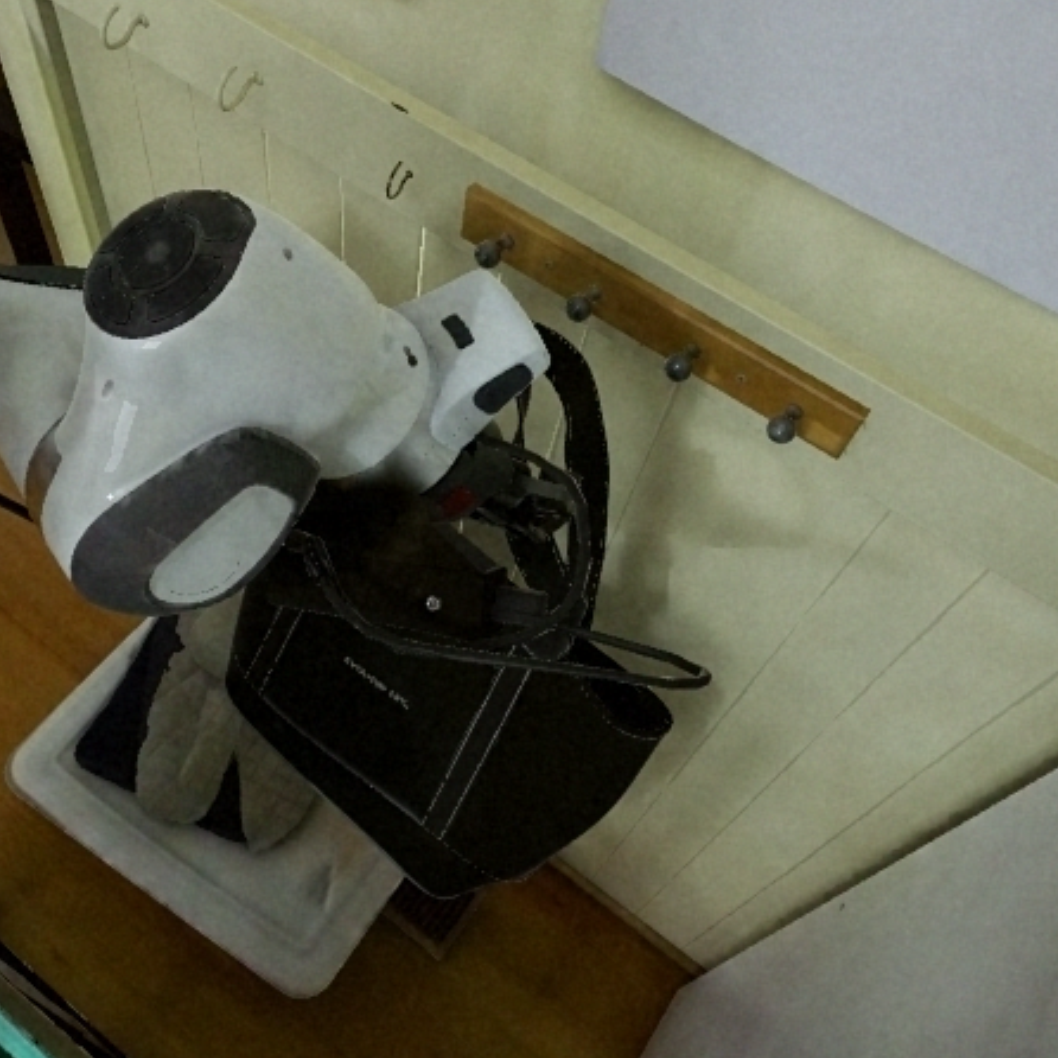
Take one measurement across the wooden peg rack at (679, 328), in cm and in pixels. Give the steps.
Real size ≈ 31.4 cm
Edges: (465, 208), (853, 434)
Size in pixels = √((853 - 465)² + (434 - 208)²) = 449 px
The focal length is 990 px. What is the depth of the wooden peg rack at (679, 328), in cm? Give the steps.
Depth = focal length × real size / size in pixels = 990 × 31.4 / 449 = 69.2 cm
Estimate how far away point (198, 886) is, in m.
1.397
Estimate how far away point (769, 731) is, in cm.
98.7
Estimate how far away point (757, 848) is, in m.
1.165
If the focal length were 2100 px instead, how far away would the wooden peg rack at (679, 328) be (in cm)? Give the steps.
Depth = focal length × real size / size in pixels = 2100 × 31.4 / 449 = 146.9 cm
